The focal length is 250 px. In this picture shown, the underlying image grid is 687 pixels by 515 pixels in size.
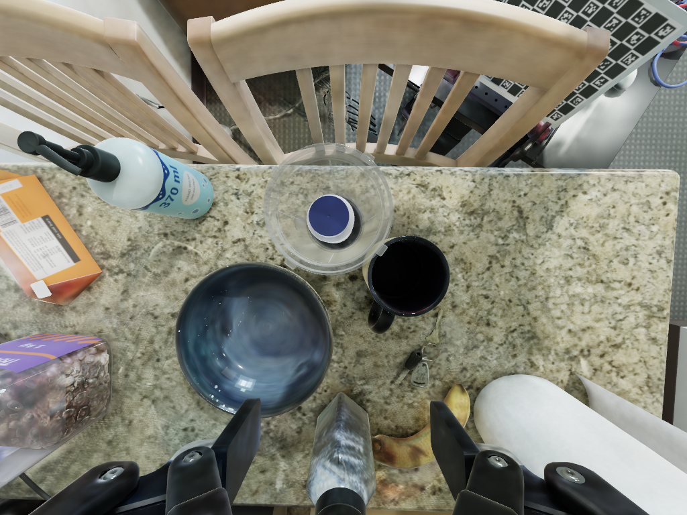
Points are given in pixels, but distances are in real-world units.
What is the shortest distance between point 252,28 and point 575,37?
13.64 inches

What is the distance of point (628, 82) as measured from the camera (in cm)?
53.1

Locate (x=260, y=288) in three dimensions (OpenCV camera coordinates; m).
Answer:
(-0.114, 0.043, 0.349)

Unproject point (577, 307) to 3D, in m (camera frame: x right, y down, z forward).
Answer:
(0.326, 0.070, 0.352)

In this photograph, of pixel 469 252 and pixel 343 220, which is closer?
pixel 343 220

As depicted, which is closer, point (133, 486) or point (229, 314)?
point (133, 486)

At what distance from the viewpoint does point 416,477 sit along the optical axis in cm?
36.7

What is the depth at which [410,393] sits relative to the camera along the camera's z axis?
362mm

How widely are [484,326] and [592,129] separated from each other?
554mm

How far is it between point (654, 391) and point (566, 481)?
19.49 inches

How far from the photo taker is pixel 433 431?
112mm

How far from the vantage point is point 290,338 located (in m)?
0.350

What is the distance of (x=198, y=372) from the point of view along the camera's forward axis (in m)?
0.312

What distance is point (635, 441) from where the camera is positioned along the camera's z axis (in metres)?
0.240

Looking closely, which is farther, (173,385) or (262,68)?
(173,385)

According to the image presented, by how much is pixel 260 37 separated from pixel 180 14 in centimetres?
119.1

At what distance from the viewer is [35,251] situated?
330 millimetres
